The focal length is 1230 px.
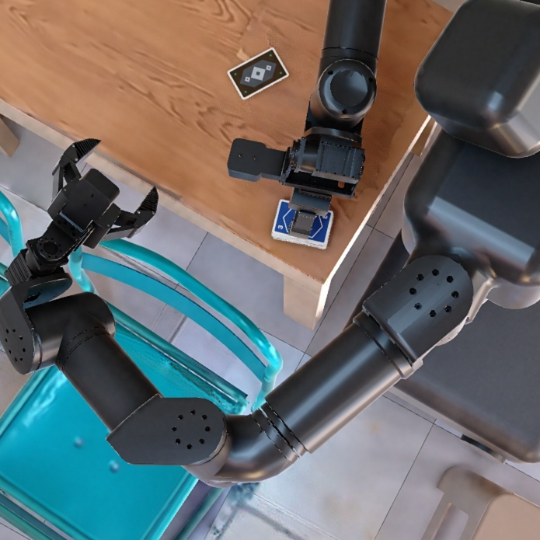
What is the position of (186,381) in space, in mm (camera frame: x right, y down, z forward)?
(-143, 193, 2113)

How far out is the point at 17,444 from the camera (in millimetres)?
2100

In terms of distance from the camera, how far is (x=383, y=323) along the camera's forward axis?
4.401 ft

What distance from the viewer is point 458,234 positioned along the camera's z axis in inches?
53.94

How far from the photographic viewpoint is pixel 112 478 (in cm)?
209.0

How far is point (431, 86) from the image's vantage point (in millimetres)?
1296

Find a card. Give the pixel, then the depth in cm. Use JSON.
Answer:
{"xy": [261, 66], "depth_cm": 191.8}

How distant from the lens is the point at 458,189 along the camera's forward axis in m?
1.369

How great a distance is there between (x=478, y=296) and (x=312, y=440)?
0.248 m

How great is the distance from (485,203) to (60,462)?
102.7cm

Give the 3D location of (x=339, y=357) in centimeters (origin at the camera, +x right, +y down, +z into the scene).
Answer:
(7.8, 9.9, 137.5)

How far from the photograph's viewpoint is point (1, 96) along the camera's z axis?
1.917m

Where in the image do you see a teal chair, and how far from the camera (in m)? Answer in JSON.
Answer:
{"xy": [9, 236], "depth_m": 1.877}

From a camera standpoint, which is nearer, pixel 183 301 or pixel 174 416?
pixel 174 416

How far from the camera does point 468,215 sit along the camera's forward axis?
1363mm

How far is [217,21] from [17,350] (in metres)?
0.701

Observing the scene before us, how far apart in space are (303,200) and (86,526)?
748 mm

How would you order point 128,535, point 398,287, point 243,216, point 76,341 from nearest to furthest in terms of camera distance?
point 398,287
point 76,341
point 243,216
point 128,535

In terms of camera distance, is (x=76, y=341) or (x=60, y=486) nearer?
(x=76, y=341)
